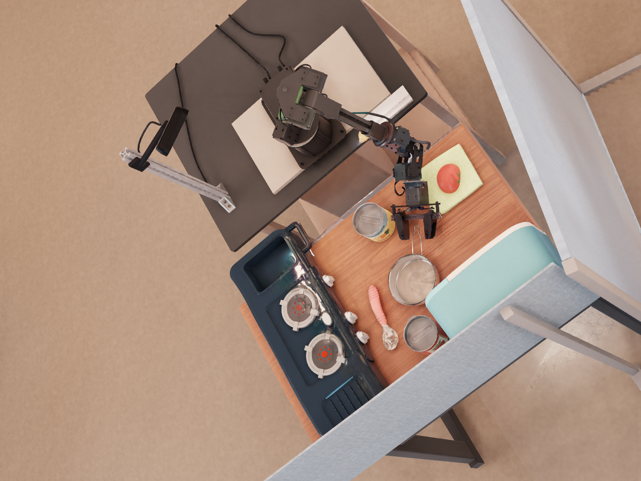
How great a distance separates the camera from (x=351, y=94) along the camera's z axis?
7.369 ft

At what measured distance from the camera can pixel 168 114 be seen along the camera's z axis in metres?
2.485

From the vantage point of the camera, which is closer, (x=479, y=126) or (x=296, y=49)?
(x=296, y=49)

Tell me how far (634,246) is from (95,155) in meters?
1.817

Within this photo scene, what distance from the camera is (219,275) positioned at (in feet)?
10.491

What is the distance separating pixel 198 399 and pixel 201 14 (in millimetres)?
1198

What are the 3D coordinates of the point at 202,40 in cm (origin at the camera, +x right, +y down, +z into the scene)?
(-36.8, -62.2, 341.7)

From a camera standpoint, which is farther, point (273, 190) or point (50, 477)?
point (50, 477)

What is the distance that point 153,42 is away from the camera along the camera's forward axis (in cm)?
351.2

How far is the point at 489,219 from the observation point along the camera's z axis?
2.046 metres

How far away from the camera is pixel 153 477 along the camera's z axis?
10.370 feet

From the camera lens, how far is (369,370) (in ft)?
6.735

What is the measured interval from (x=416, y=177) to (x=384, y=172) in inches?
23.93

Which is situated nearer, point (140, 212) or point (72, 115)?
point (140, 212)

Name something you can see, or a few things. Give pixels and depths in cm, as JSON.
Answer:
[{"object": "silver metal pan", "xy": [408, 284], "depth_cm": 209.5}, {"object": "spoon", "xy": [379, 313], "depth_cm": 209.9}, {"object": "toy stove", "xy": [287, 311], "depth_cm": 216.4}, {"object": "red tomato", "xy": [446, 176], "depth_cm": 206.8}]

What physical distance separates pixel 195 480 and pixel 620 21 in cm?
168.2

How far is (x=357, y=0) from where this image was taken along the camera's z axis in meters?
2.300

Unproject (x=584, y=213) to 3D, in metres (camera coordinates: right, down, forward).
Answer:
(0.491, -0.051, 2.042)
